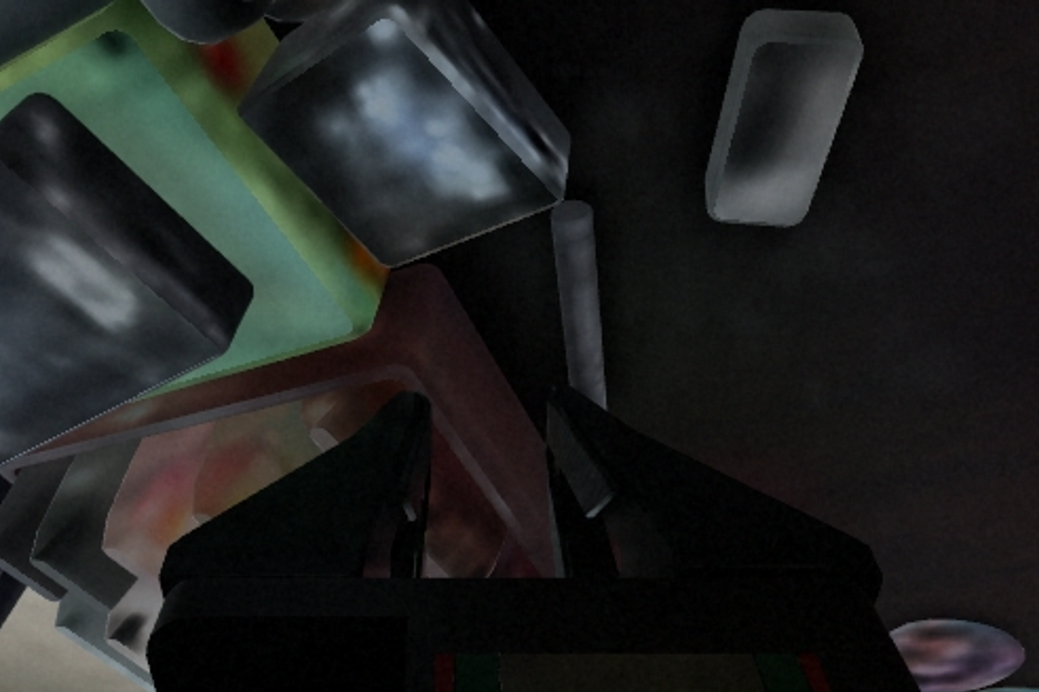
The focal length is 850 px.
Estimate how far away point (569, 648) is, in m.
0.075
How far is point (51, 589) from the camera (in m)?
0.247
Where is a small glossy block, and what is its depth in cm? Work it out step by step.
Position in the image: (355, 125)
Edges: (319, 198), (508, 54)
Size in the image = sqrt((508 - 319)**2 + (198 - 54)**2) = 238 px
Physical size ~ 4.9 cm
Depth = focal length * physical size / size in the image = 850 * 4.9 / 238 = 17.5 cm
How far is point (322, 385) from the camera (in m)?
0.205
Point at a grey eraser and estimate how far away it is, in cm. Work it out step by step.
Position in the image: (776, 112)
Edges: (757, 223), (808, 11)
Size in the image = sqrt((808 - 757)**2 + (223 - 11)**2) = 218 px
Physical size ~ 4.3 cm
Depth = focal length * physical size / size in the image = 850 * 4.3 / 218 = 16.8 cm
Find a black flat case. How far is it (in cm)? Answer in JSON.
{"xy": [9, 292], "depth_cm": 17.1}
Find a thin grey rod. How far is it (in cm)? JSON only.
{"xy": [579, 300], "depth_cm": 21.3}
